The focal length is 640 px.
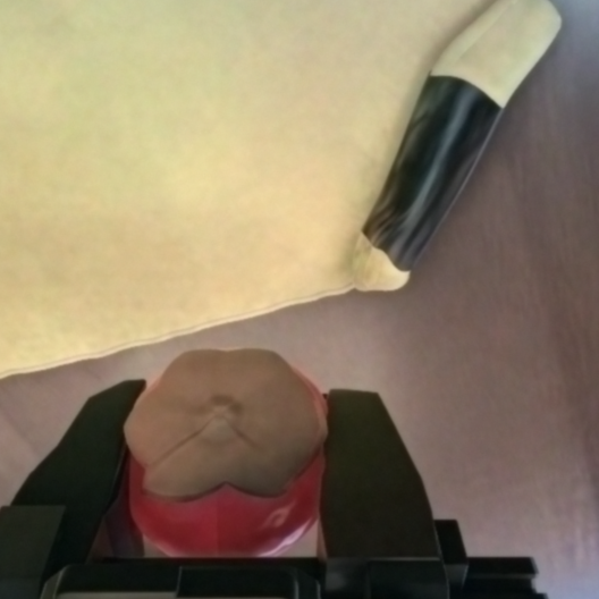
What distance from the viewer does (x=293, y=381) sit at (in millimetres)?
118

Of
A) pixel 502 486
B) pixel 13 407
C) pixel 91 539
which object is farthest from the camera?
pixel 502 486

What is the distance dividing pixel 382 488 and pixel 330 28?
10.3 centimetres

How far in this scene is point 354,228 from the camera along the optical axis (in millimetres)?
176

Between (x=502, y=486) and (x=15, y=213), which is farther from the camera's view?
(x=502, y=486)

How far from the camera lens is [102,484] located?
0.105 metres

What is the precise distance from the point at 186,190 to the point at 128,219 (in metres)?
0.019

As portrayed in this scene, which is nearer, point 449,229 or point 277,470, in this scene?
point 277,470

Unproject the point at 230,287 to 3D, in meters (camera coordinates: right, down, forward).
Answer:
(-0.020, -0.004, 0.187)

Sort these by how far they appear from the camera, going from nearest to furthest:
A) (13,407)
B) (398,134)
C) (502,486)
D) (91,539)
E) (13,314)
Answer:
(91,539) < (398,134) < (13,314) < (13,407) < (502,486)

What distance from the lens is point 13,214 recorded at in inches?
6.72

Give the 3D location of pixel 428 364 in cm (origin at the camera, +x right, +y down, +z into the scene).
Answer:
(4.2, 2.1, 20.9)

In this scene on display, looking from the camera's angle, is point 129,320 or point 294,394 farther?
point 129,320

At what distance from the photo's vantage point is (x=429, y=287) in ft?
0.630

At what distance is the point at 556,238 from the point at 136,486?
135mm

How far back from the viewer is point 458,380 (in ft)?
0.701

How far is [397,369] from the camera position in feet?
0.689

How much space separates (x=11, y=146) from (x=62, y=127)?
0.049 feet

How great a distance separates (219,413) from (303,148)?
80mm

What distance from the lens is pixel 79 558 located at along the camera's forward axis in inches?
3.71

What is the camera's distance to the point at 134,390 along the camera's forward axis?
0.126m

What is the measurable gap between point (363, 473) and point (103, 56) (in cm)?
11.2

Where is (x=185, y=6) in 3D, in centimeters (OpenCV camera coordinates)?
(-2.6, -6.7, 14.2)
